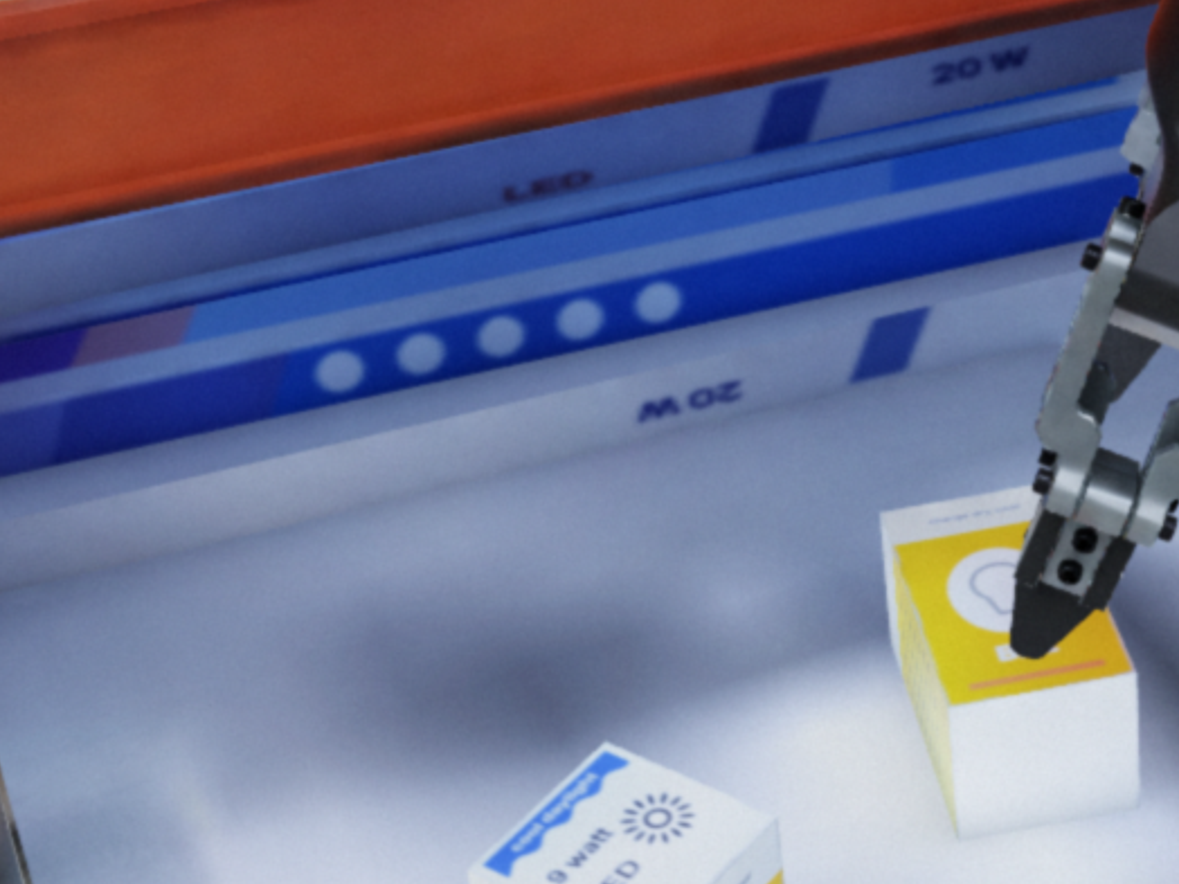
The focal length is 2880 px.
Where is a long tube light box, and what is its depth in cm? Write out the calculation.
Pixel: (748, 363)
Edges: (518, 364), (541, 465)
Size in the image = sqrt((541 - 518)^2 + (465 - 364)^2) = 104 px
Actual size: about 3.8 cm
Depth = focal length * actual size / size in the image = 2880 * 3.8 / 104 = 105.2 cm
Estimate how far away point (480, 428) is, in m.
1.053
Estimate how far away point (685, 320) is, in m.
1.083
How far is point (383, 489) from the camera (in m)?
1.054
